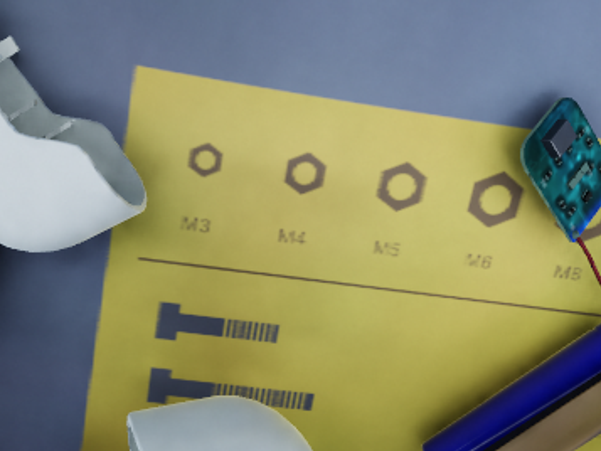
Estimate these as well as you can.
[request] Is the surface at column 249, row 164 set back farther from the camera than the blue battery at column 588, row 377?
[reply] No
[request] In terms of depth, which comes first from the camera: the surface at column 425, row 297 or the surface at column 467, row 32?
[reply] The surface at column 467, row 32 is the nearer one.
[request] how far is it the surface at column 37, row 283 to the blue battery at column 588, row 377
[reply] About 158 mm apart.
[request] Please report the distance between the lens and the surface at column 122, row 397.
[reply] Looks like 166 mm.
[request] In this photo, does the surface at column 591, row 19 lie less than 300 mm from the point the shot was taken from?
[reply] Yes
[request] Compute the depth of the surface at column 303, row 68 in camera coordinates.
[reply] 143 mm.
